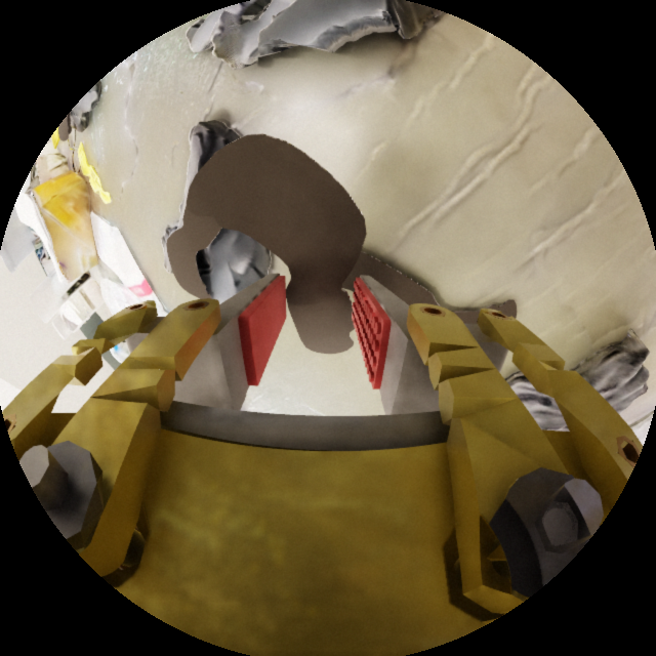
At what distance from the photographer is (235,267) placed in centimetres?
16.7

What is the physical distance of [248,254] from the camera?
0.167 meters

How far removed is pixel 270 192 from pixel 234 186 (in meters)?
0.013

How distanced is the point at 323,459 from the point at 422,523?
0.011 metres

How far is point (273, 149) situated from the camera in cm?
5.4

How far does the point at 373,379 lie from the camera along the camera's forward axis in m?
0.064

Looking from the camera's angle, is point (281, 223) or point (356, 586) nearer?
point (356, 586)

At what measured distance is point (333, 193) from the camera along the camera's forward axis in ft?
0.227

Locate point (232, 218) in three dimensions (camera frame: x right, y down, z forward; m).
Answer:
(-0.036, -0.041, 0.075)

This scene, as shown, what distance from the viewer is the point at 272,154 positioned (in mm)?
56

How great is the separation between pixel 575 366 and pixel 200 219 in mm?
331

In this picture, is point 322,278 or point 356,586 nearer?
point 356,586

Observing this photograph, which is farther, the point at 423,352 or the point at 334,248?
the point at 334,248

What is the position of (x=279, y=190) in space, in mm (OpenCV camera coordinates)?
(-16, -46, 67)

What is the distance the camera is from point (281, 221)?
3.07 inches

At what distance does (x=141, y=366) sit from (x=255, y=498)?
0.023 meters

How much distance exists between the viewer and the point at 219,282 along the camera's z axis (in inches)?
7.24
